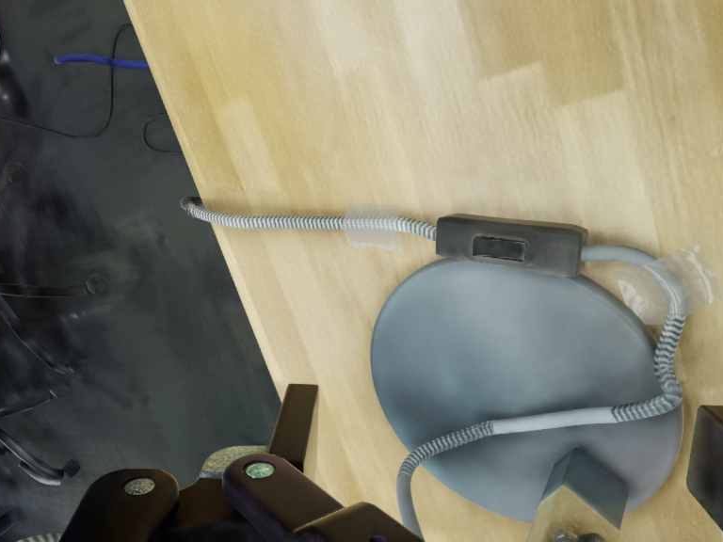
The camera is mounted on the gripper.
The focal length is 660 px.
Could you estimate how far the black cord switch @ (482, 248) is from the camera, in cm? A rough figure will do. Just the number.

27

Could you estimate how far pixel (476, 401) is from the camera, in cm? A rough figure will do. Just the number.

32

Could you estimate how far pixel (194, 228) is from the camera, in cm? A rough figure will do. Just the number.

146

Could you estimate how far pixel (285, 328) is from the camera, in cm? A rough figure will do. Just the number.

39

